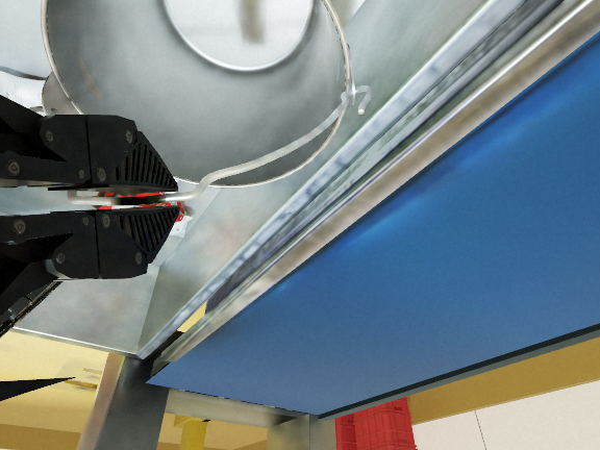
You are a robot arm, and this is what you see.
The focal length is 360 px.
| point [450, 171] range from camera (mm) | 329 |
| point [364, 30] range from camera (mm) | 436 |
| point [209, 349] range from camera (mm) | 645 |
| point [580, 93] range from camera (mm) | 271 |
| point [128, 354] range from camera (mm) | 786 |
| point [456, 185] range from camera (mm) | 343 |
